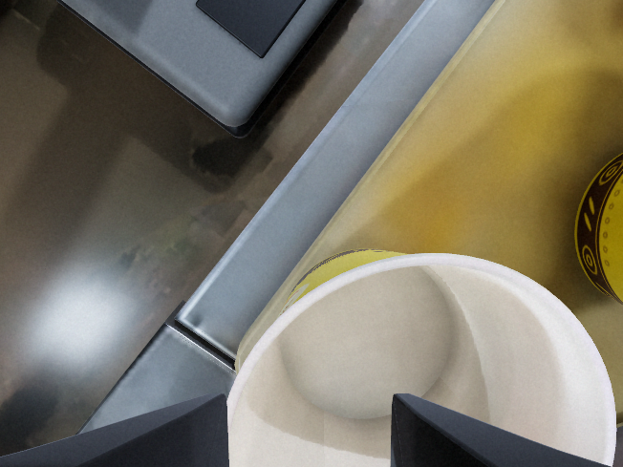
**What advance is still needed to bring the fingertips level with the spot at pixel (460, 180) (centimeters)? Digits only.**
15.8

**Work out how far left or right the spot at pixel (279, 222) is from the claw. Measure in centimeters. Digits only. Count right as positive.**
-2.2

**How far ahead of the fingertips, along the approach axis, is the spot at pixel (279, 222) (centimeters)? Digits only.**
16.7

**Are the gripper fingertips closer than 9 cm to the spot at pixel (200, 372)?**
No.

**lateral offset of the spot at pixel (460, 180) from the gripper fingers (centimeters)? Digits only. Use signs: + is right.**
6.8

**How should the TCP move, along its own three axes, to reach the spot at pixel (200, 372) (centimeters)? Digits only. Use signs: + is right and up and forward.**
[-6.5, -6.9, 16.2]

